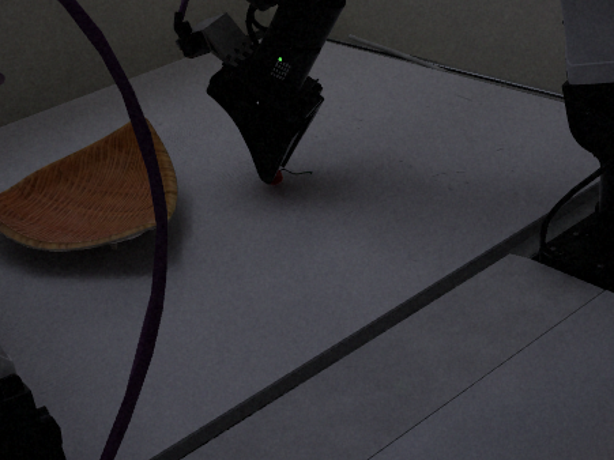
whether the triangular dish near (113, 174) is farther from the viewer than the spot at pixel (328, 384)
Yes
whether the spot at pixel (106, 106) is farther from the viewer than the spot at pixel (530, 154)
Yes
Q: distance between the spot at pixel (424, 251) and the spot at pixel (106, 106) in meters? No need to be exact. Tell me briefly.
About 0.59 m apart.
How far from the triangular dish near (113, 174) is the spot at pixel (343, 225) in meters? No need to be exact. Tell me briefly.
It's about 0.27 m.
